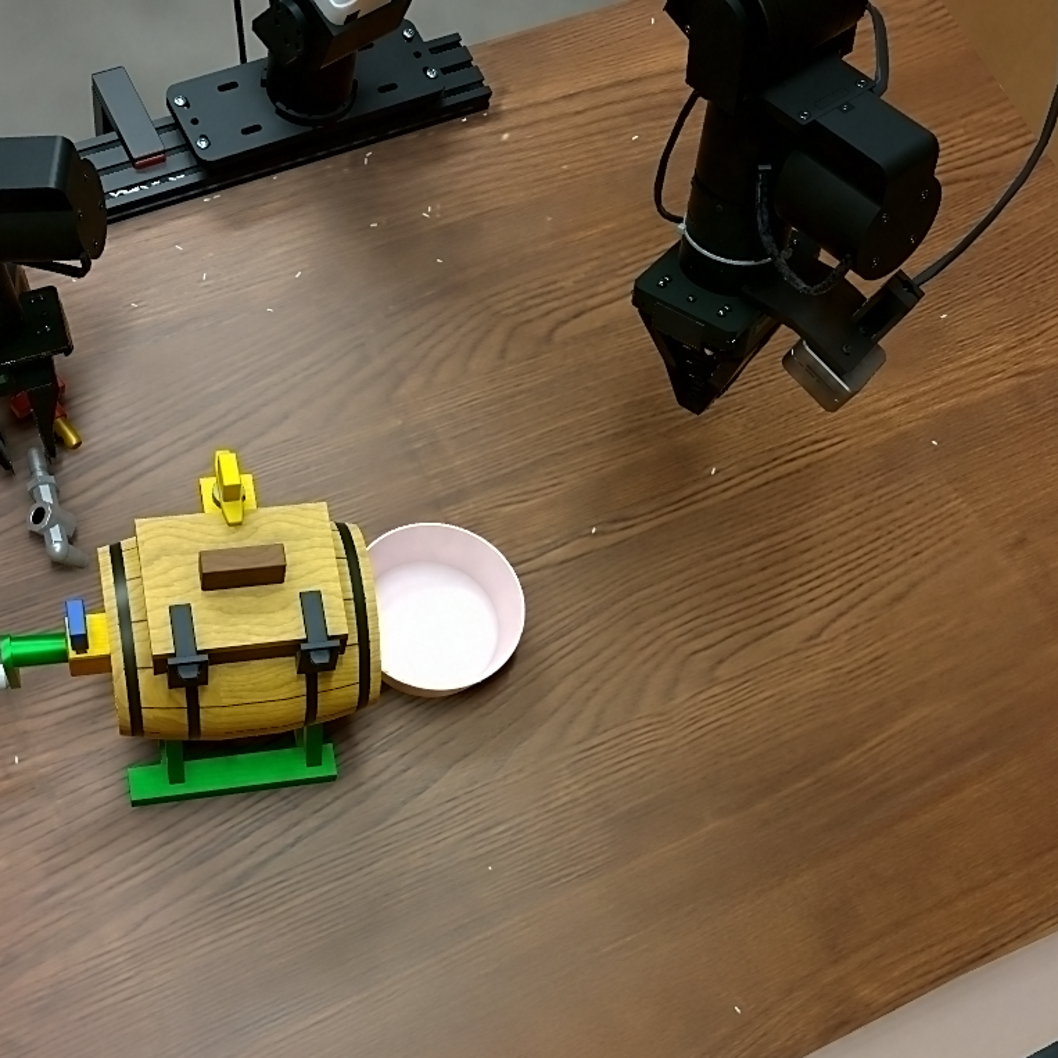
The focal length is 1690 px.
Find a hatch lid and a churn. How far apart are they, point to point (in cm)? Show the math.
Hatch lid: pixel (284, 590), depth ≈ 94.0 cm
Churn: pixel (165, 699), depth ≈ 95.2 cm
Offset in the image plane ≈ 9.2 cm
Depth offset = 95.2 − 94.0 = 1.2 cm
Distance = √(offset in the image plane² + depth offset²) = √(9.2² + 1.2²) = 9.3 cm
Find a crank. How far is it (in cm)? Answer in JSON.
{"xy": [22, 648], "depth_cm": 97.4}
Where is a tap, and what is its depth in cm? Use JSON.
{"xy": [61, 527], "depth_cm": 111.4}
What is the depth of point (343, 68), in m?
1.185
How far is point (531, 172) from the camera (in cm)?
130.2
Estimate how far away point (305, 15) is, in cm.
110.7
